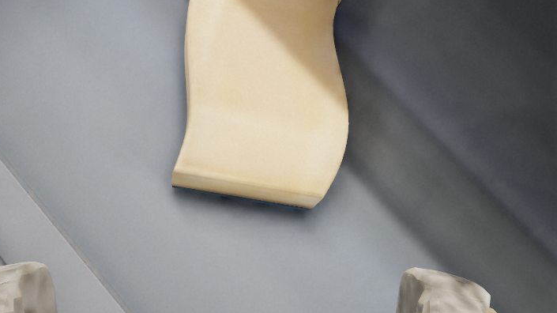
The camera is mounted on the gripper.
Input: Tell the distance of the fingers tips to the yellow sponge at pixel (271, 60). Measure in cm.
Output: 16.3
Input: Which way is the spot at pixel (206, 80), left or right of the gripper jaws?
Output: left
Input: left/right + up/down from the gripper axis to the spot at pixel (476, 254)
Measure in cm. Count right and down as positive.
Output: (11.3, 7.2)
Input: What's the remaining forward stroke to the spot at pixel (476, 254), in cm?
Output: 14.4
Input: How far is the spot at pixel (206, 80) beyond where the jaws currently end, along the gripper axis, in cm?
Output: 15.1
